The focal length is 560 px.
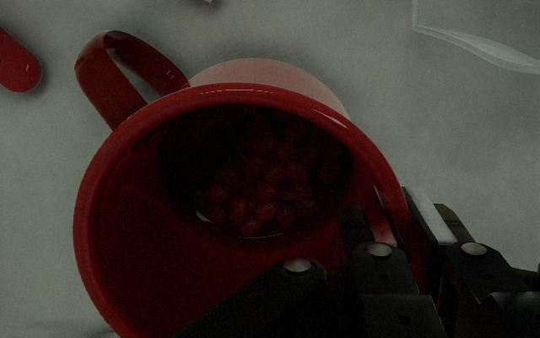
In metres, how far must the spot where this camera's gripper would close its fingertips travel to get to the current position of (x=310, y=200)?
0.059

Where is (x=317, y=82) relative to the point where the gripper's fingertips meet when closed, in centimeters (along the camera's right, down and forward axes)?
(-1.7, -4.5, 3.0)

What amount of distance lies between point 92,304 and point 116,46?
0.130 m

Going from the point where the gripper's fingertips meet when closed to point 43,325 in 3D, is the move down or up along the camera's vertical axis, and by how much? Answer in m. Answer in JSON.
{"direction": "down", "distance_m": 0.058}

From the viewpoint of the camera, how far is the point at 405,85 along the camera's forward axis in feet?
0.719

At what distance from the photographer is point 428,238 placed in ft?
0.429

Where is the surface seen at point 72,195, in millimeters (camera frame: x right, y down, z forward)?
(-83, 11, 236)

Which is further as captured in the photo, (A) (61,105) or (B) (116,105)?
(A) (61,105)

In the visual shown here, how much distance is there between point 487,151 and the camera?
229mm

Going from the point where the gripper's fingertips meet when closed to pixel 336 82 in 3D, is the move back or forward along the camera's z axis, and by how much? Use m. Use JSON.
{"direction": "forward", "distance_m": 0.052}

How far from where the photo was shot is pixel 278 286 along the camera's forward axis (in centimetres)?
11.0

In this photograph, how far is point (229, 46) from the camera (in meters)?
0.214

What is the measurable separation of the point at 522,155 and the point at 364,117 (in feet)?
0.223

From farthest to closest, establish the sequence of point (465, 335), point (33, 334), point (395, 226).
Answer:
point (33, 334), point (395, 226), point (465, 335)

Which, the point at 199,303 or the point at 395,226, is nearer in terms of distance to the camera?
the point at 395,226

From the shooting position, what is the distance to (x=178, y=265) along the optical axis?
19.8cm

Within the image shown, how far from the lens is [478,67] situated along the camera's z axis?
0.217 m

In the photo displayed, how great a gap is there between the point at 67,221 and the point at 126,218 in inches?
2.96

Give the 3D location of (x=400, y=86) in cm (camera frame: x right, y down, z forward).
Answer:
(5.1, -3.2, 21.9)

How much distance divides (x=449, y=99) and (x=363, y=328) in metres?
0.148

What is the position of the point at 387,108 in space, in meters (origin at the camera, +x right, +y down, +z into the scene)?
(0.047, -0.024, 0.222)

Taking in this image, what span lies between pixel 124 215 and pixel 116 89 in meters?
0.044

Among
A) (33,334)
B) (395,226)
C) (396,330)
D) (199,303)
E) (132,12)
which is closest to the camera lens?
(396,330)

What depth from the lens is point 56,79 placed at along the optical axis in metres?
0.218

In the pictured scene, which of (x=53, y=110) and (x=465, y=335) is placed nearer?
(x=465, y=335)

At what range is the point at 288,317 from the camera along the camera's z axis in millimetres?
104

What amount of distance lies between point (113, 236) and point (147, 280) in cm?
2.1
